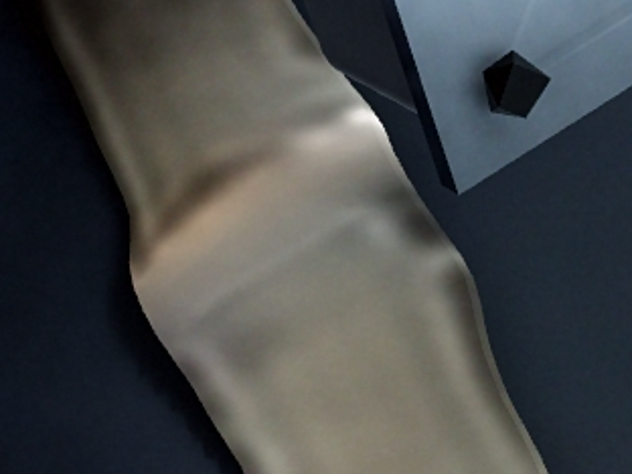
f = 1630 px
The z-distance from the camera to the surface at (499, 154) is 104 mm.
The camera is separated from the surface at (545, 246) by 189 mm.
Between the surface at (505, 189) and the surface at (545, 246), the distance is 9 mm.
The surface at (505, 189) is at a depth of 193 mm.
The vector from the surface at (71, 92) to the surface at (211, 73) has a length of 18 mm.
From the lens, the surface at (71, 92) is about 202 mm away.
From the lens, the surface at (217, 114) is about 192 mm away.
